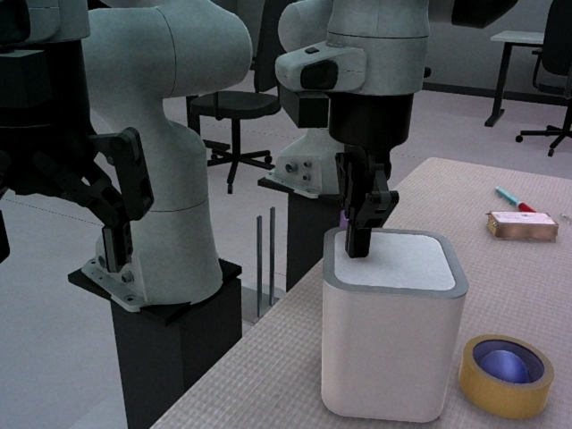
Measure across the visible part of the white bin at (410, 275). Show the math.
Physical size ≈ 20.6 cm
Opposite edges: (388, 420), (398, 228)
Apparent size = √((398 − 388)² + (420 − 228)²) = 192 px
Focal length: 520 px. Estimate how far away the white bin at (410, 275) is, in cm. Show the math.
Depth = focal length × physical size ÷ apparent size = 520 × 20.6 ÷ 192 = 55.8 cm
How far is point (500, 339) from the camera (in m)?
0.629
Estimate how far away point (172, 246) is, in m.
0.711
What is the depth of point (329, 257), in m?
0.546
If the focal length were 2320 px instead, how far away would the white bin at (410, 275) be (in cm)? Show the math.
Depth = focal length × physical size ÷ apparent size = 2320 × 20.6 ÷ 192 = 248.9 cm
